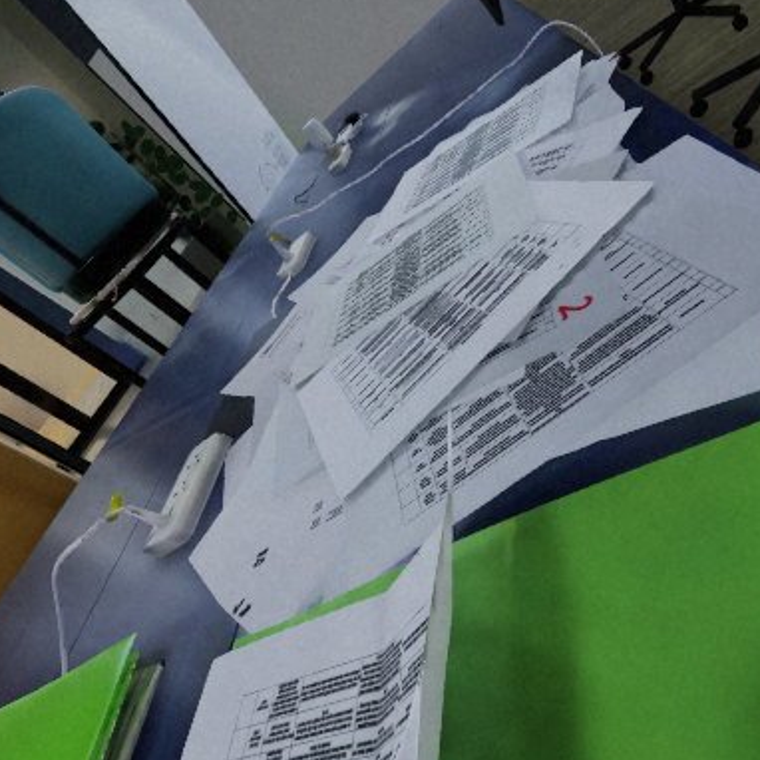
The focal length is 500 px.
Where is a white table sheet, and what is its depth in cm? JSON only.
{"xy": [546, 104], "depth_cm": 62.8}
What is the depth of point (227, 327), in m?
1.051
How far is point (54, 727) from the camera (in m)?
0.384
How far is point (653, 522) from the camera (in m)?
0.217
